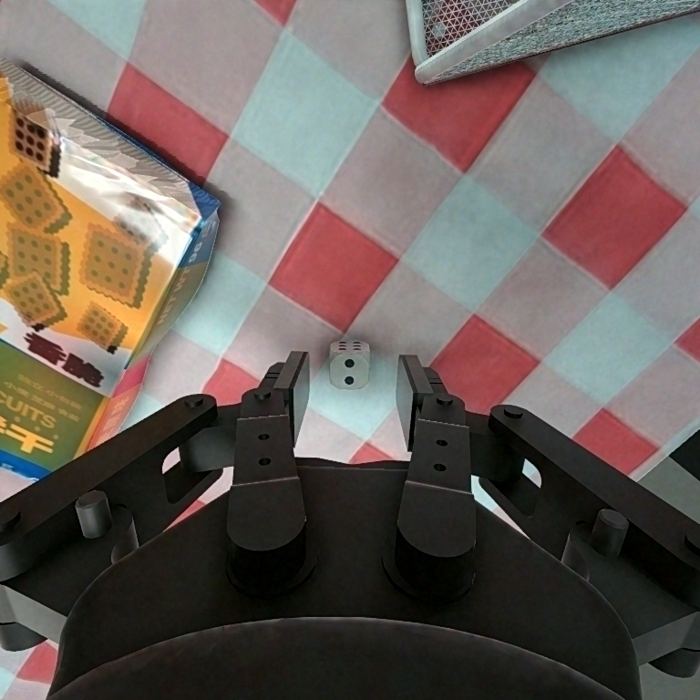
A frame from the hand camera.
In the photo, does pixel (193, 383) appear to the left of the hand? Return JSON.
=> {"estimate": true}
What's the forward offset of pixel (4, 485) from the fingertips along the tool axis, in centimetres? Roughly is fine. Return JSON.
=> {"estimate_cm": 2}
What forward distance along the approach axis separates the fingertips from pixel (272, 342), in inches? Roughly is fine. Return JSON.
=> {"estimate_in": 1}
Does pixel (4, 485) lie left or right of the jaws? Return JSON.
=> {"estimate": "left"}
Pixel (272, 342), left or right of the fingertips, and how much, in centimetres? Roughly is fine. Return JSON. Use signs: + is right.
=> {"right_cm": -4}
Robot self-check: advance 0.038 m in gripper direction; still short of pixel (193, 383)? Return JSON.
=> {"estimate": false}
